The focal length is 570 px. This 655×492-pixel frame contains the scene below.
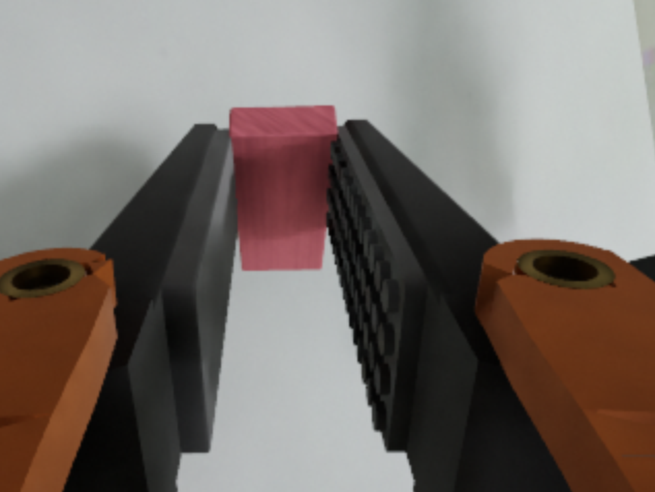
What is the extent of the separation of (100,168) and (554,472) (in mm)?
124

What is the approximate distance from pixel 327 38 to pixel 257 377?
0.115m

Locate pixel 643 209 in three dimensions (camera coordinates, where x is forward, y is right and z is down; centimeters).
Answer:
(43.6, 21.5, -2.3)

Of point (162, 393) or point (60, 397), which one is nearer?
point (60, 397)

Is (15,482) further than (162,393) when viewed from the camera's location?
No

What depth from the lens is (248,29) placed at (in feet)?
0.573

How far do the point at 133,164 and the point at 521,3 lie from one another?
0.782ft

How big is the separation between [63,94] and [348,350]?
4.79 inches

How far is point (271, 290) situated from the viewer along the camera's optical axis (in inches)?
6.90

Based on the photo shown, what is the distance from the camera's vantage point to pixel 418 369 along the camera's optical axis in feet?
0.178

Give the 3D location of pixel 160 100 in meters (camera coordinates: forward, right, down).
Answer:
(0.150, -0.045, -0.038)

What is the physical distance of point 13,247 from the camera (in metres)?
0.119

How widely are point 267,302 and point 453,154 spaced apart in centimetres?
12.2

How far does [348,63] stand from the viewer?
20.8cm

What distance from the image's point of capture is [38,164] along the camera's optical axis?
12.5 cm

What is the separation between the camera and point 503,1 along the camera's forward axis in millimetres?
294

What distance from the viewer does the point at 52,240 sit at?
0.126 metres

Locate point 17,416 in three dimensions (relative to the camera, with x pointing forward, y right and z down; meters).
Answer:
(0.025, -0.015, 0.008)

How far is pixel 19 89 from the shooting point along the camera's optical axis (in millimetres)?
123

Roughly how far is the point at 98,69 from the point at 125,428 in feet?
0.400
